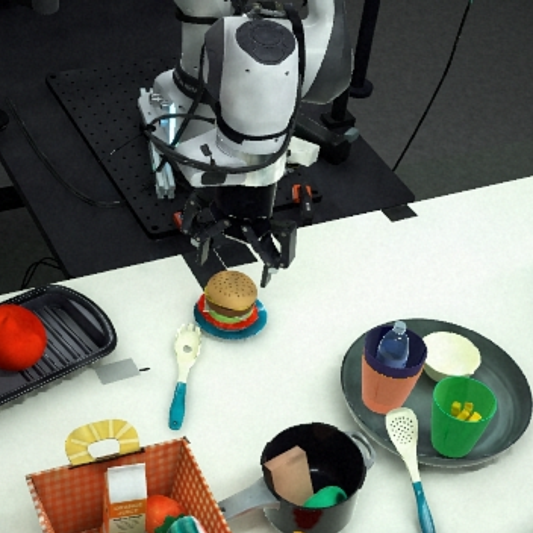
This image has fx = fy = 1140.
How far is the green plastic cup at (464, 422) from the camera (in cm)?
138.8
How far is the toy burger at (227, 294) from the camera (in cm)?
151.3
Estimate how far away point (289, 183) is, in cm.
184.3
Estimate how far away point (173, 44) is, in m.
2.13
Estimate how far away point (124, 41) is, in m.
2.11
